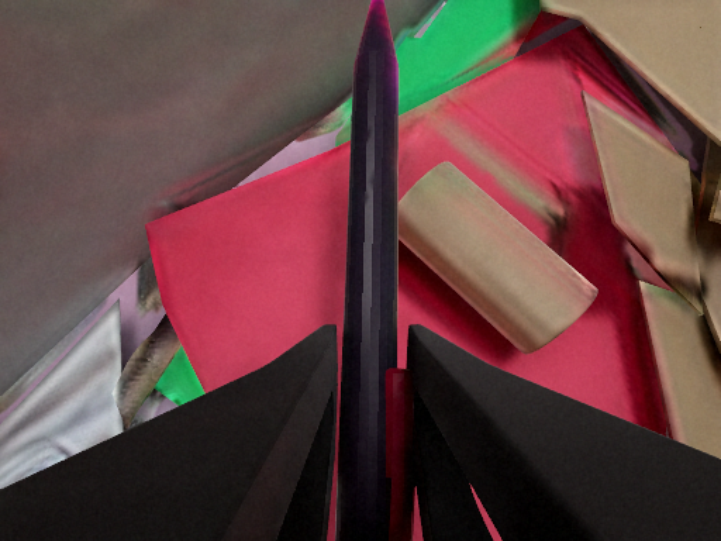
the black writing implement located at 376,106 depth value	10 centimetres.
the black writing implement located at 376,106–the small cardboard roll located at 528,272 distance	8 centimetres.
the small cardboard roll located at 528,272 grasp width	3 centimetres.
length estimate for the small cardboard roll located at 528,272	7 centimetres.
